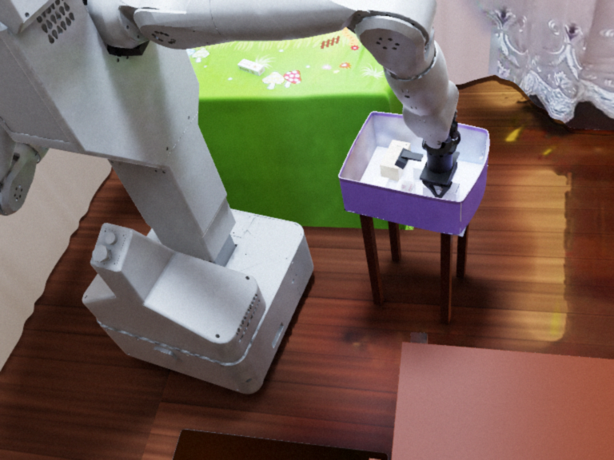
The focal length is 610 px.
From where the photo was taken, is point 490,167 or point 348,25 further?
point 490,167

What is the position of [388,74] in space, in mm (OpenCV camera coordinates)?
(139, -266, 1038)

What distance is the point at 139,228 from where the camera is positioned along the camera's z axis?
2.305 meters

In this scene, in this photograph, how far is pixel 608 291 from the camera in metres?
1.818

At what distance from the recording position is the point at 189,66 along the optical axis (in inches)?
54.91

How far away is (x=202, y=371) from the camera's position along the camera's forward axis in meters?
1.735

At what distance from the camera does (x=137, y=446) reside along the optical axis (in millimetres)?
1773

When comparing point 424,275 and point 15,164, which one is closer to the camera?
point 15,164

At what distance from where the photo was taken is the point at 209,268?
159.4 cm

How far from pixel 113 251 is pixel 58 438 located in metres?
0.786

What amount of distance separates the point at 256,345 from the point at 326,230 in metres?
0.609

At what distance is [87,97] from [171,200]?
427 mm

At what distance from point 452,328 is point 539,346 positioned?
0.818 ft

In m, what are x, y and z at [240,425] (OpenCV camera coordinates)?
(-0.194, 0.567, 1.759)

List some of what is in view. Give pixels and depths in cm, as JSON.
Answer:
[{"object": "small white box", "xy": [247, 64], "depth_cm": 178.2}, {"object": "stool", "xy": [376, 280], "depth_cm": 180.5}]

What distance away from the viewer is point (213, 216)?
5.338 feet

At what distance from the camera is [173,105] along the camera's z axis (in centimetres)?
136.5

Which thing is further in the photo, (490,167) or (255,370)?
(490,167)
